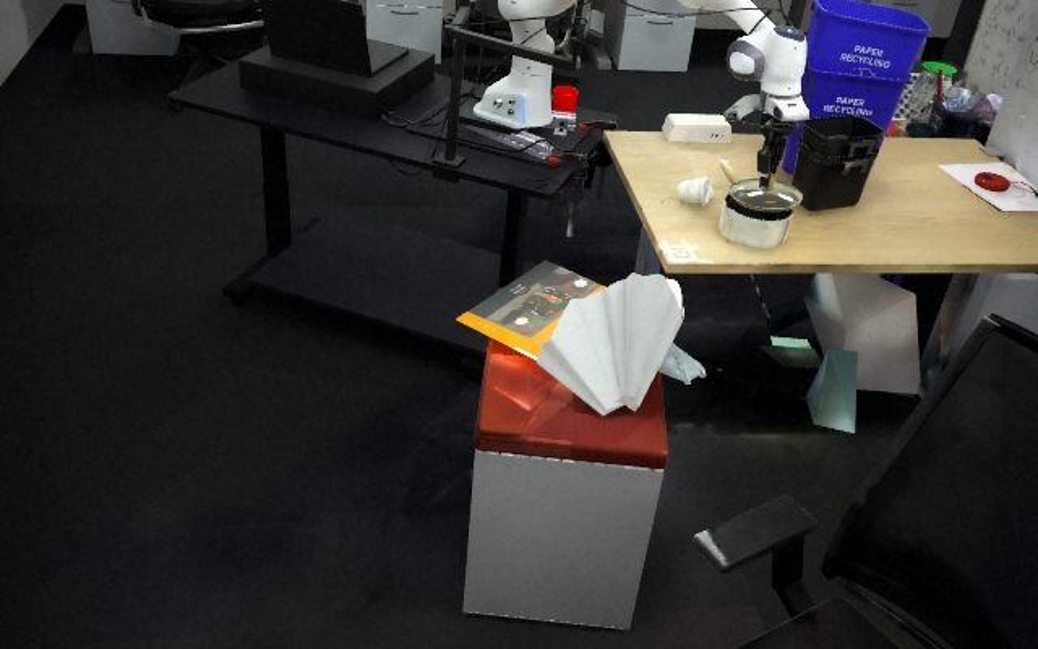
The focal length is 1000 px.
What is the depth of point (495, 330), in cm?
224.4
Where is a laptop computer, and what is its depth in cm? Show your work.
Location: (326, 39)
Opposite edges: (263, 18), (408, 50)
Apparent span = √((408 - 263)² + (50 - 18)²) = 148 px
True span ≈ 43.7 cm
Distance = focal length × true span / apparent span = 1000 × 43.7 / 148 = 295.3 cm
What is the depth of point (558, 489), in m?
2.076
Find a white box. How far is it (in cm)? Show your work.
Location: (690, 130)
Opposite edges: (661, 128), (731, 128)
Apparent span = 731 - 661 = 70 px
True span ≈ 19.6 cm
Distance = focal length × true span / apparent span = 1000 × 19.6 / 70 = 280.0 cm
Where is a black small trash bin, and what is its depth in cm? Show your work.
Location: (862, 141)
Opposite edges: (801, 136), (883, 136)
Apparent span = 883 - 801 = 82 px
True span ≈ 19.8 cm
Distance = focal length × true span / apparent span = 1000 × 19.8 / 82 = 241.5 cm
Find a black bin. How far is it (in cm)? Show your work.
Location: (832, 187)
Opposite edges: (793, 173), (865, 182)
Apparent span = √((865 - 793)² + (182 - 173)²) = 73 px
True span ≈ 18.4 cm
Distance = focal length × true span / apparent span = 1000 × 18.4 / 73 = 252.1 cm
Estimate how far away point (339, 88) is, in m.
2.827
